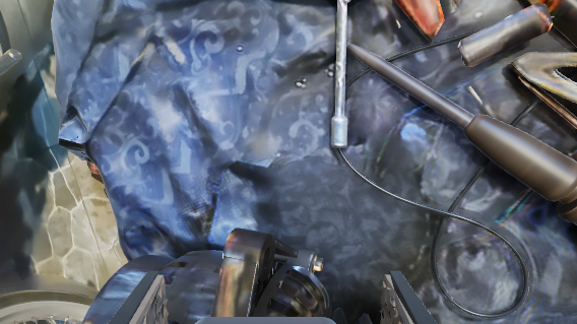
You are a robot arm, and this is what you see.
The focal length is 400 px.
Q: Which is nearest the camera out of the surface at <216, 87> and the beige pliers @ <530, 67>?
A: The beige pliers @ <530, 67>
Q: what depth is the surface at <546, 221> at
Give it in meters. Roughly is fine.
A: 0.24m
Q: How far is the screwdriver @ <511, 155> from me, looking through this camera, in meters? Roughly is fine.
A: 0.22m
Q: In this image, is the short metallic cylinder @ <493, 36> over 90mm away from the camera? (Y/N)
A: Y
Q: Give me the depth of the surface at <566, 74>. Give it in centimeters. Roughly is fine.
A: 22cm
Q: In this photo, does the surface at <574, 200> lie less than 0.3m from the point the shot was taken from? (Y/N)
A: Y
